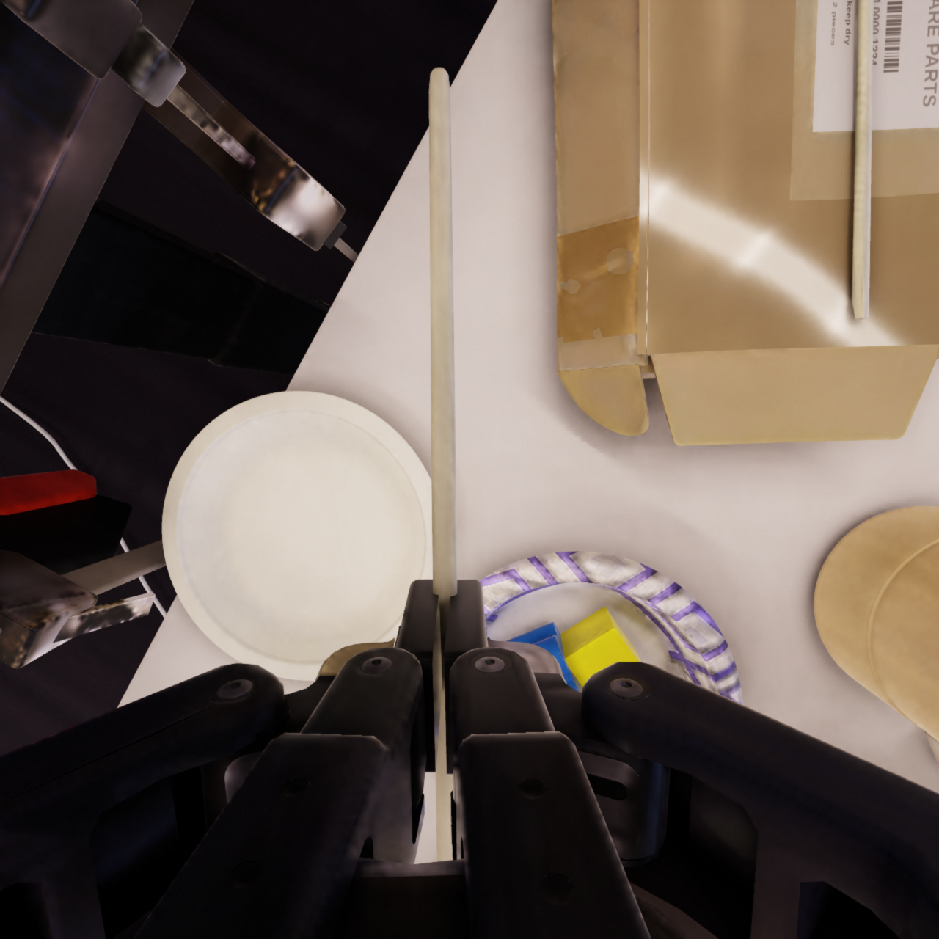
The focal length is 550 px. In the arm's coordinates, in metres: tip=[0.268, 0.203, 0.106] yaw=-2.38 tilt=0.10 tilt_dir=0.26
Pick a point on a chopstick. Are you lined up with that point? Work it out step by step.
Chopstick: pixel (861, 213)
Spot straight below the gripper: (488, 499)
Offset right in the picture ≈ 0.144 m
Offset up in the picture ≈ 0.122 m
Picture right, in the arm's axes = (cos(yaw), sin(yaw)) = (cos(-2.38), sin(-2.38)) = (-0.724, -0.690)
Picture up, in the arm's axes = (-sin(yaw), cos(yaw)) = (0.690, -0.724)
Move = offset right · picture right + offset up · picture up = 0.144 · (-0.724, -0.690) + 0.122 · (0.690, -0.724) = (-0.020, -0.188) m
New position = tip + move = (0.268, 0.203) + (-0.020, -0.188) = (0.248, 0.015) m
Distance to move = √((-0.020)² + (-0.188)²) = 0.189 m
Lined up (within 0.02 m)? 0.189 ≥ 0.02, so no
